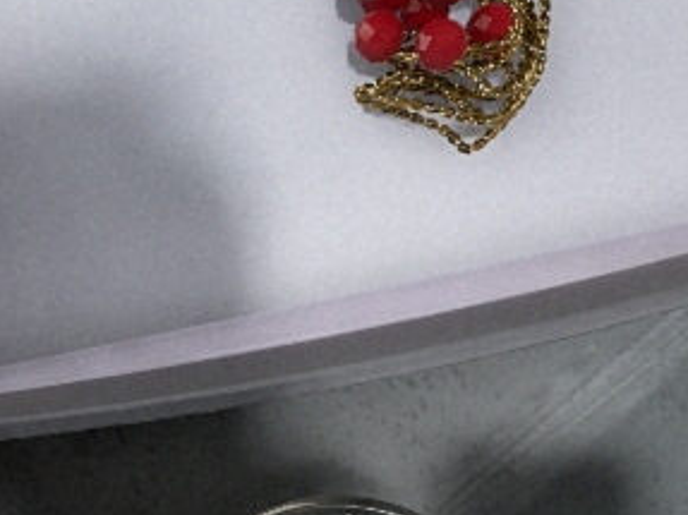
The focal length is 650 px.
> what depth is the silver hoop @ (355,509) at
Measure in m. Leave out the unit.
0.083
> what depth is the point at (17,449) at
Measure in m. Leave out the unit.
0.113
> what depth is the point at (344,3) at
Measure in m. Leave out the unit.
0.126
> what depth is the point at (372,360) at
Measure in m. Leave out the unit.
0.085
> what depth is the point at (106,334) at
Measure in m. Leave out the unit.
0.113
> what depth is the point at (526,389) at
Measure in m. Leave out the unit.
0.131
